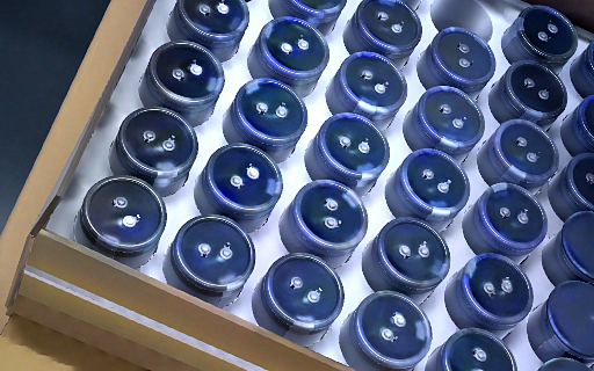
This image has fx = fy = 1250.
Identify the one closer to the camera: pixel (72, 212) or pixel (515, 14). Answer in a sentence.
That would be pixel (72, 212).
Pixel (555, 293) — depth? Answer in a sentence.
It's roughly 0.606 m from the lens.
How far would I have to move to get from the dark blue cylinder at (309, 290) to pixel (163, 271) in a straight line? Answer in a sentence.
I'd say 0.067 m.
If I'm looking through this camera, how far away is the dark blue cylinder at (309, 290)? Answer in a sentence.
That's 0.566 m.
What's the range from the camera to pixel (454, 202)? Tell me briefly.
Looks like 0.620 m.
